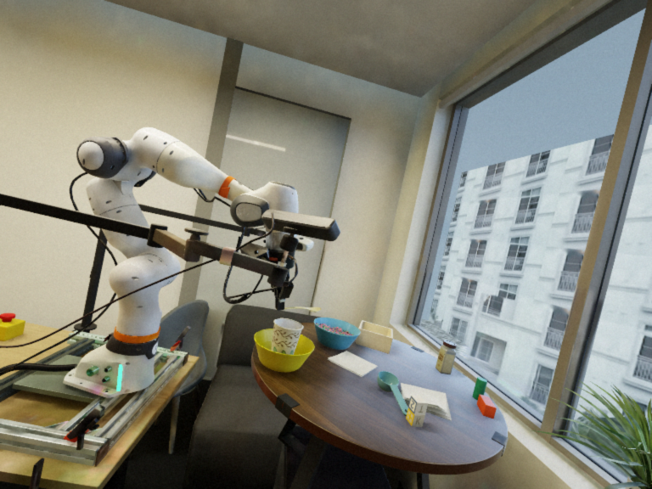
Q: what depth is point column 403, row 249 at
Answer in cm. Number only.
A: 237.7
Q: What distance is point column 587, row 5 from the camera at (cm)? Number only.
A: 120.1
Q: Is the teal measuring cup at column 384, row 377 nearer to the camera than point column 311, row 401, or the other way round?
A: point column 311, row 401
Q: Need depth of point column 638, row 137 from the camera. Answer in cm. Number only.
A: 107.7
